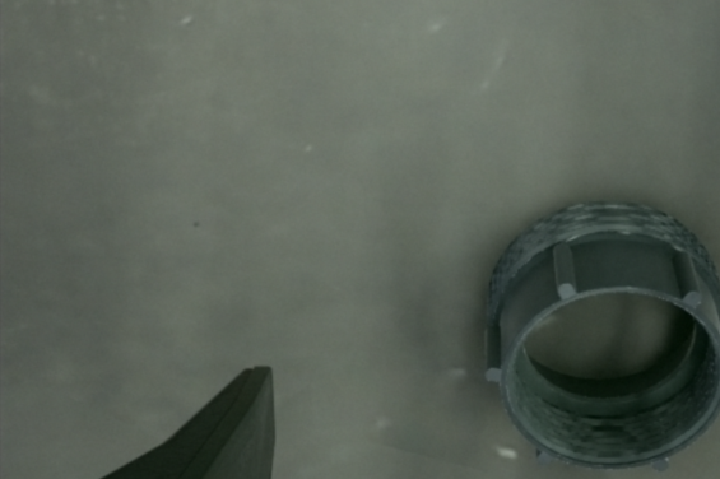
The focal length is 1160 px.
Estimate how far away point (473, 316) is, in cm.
28.7
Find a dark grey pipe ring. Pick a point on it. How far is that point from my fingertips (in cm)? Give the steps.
Where the fingertips would meet: pixel (527, 461), depth ≈ 18.2 cm
Dark grey pipe ring: pixel (590, 233), depth ≈ 26.1 cm
Forward = object depth - fingertip depth = 26.1 - 18.2 = 7.9 cm
Right of the fingertips ≈ 1.7 cm
Down from the fingertips ≈ -3.0 cm
Straight-line distance = √(forward² + right² + down²) = √(7.9² + 1.7² + (-3.0)²) = 8.6 cm
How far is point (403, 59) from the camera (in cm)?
25.5
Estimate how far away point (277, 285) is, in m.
0.28
